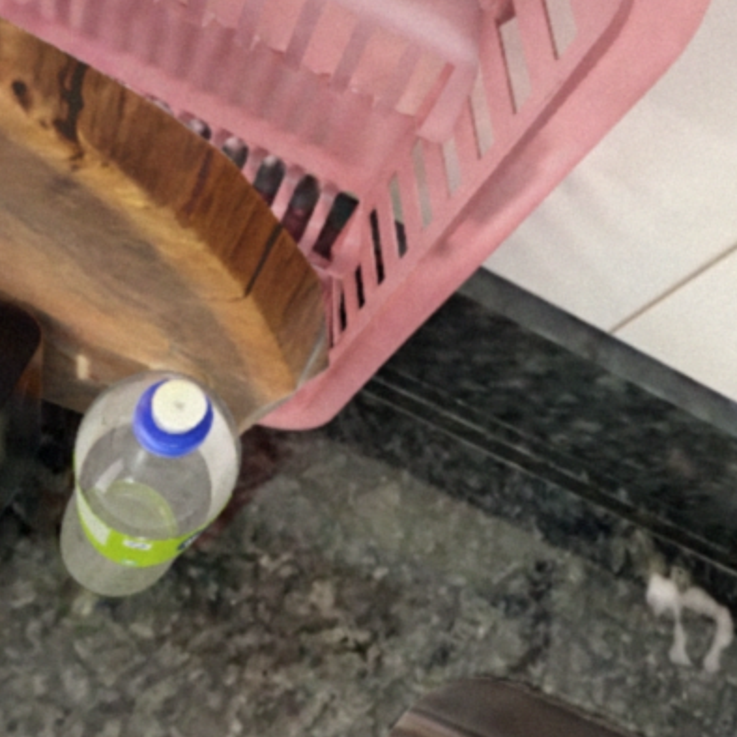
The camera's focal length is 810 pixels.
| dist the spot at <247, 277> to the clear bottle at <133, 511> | 0.094 meters |
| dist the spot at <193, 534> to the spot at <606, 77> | 0.215 meters |
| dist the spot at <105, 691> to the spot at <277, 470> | 0.161 meters |
